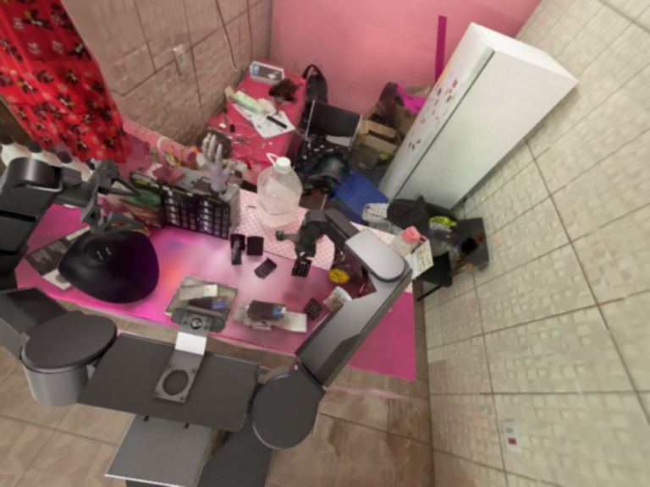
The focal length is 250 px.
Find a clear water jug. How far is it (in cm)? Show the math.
Pixel: (278, 187)
Opposite edges: (257, 187), (300, 197)
Size in pixels = √((300 - 257)² + (197 - 187)²) = 44 px
Actual size ≈ 17.1 cm
Distance from the camera = focal length × actual size / size in pixels = 250 × 17.1 / 44 = 97.2 cm
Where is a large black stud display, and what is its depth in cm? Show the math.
Pixel: (220, 213)
Opposite edges: (198, 216), (229, 218)
Size in pixels = √((229 - 198)² + (218 - 216)²) = 31 px
Actual size ≈ 11.7 cm
Distance from the camera = focal length × actual size / size in pixels = 250 × 11.7 / 31 = 94.4 cm
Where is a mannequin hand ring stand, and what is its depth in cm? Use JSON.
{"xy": [221, 192], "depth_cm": 90.7}
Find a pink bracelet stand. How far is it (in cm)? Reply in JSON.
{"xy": [145, 134], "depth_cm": 80.2}
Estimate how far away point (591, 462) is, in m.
0.924
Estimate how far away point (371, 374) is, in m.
1.839
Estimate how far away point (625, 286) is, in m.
0.977
